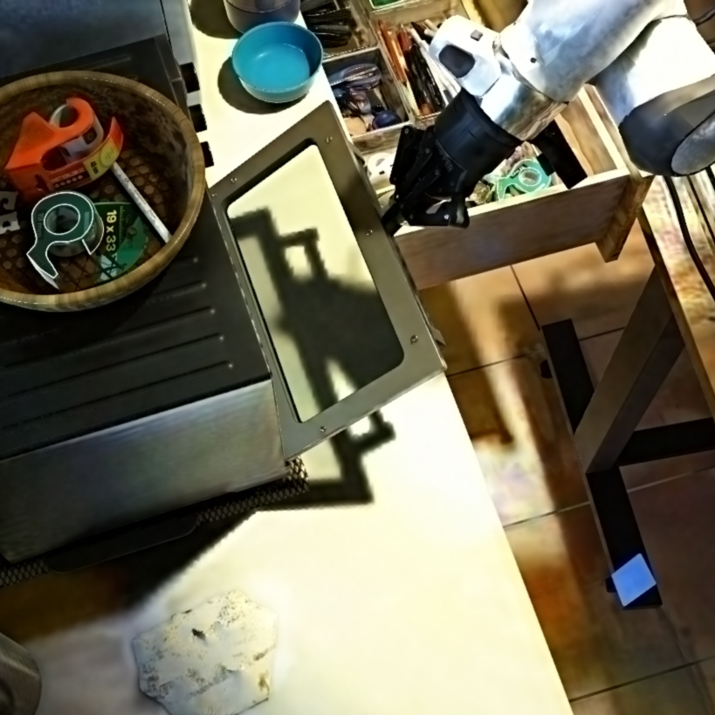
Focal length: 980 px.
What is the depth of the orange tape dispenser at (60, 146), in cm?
86.8
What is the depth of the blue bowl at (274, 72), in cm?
126.6
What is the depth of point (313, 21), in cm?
156.5
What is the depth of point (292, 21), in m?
1.323
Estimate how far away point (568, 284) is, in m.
2.234
